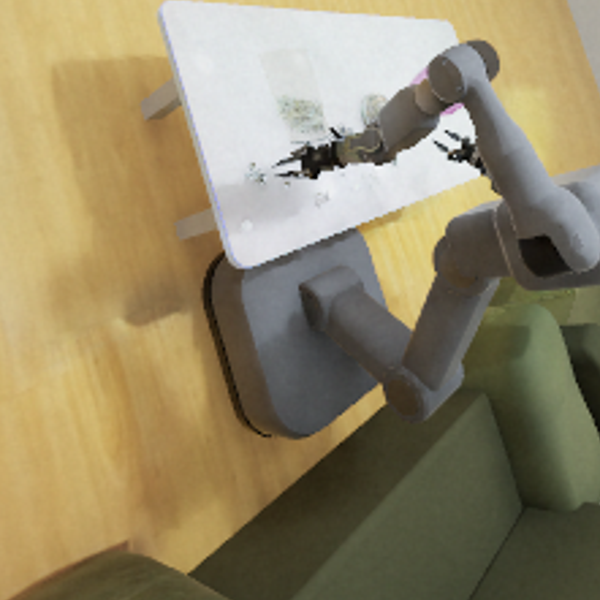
- What's the camera depth reading for the point at (128, 574)?
(a) 0.33 meters
(b) 2.61 meters
(c) 1.31 meters
(d) 0.65 meters
- (c)
- What's the camera depth reading for the point at (248, 549)?
(a) 0.90 meters
(b) 1.65 meters
(c) 0.49 meters
(d) 0.27 meters
- (b)
- What's the camera depth reading for the point at (492, 427)?
(a) 1.93 meters
(b) 3.72 meters
- (a)
